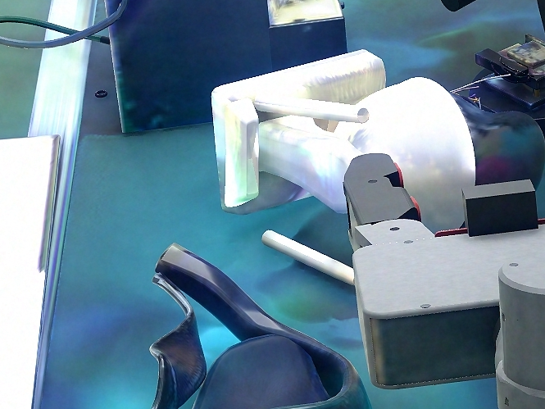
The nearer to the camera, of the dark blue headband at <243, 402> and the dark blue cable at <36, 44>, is the dark blue headband.
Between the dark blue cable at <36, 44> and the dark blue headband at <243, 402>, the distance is 47 centimeters.
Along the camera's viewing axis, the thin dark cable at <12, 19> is 217 centimeters out.
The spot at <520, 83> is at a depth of 193 centimeters.
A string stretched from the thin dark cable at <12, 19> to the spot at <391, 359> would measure 94 centimeters.
